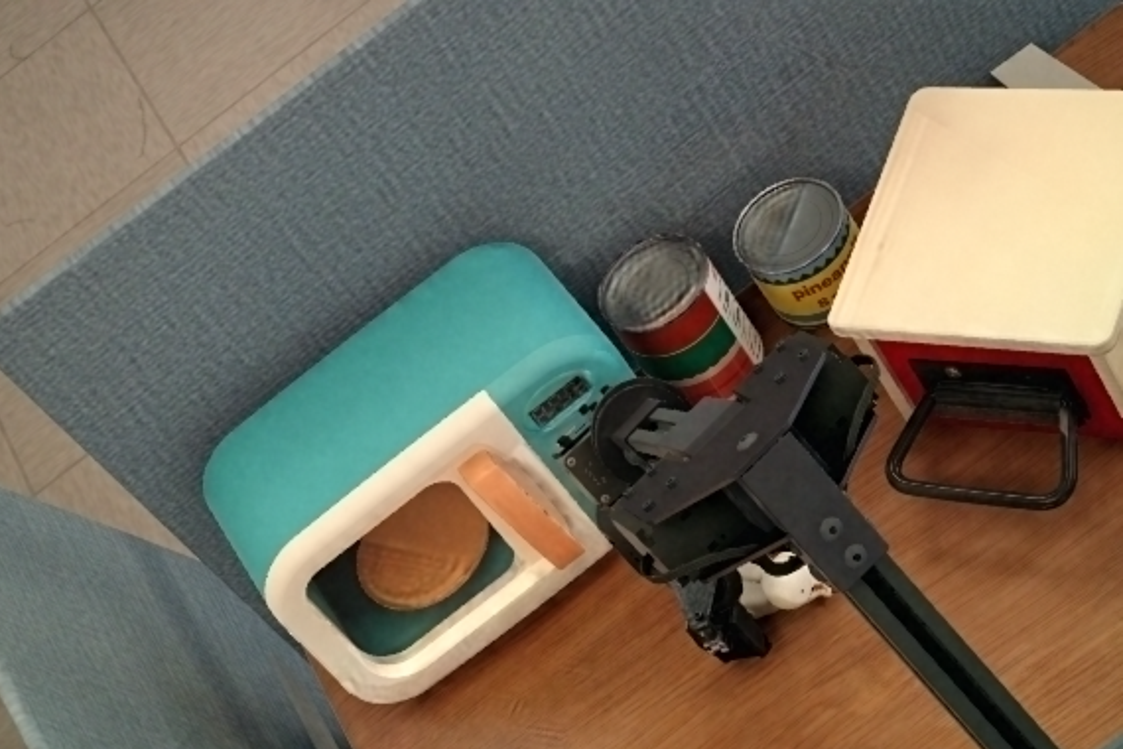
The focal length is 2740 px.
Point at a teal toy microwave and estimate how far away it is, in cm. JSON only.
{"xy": [471, 379], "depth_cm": 137.1}
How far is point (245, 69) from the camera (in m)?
2.936
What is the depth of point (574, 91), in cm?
141.8
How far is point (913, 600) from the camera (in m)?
0.993
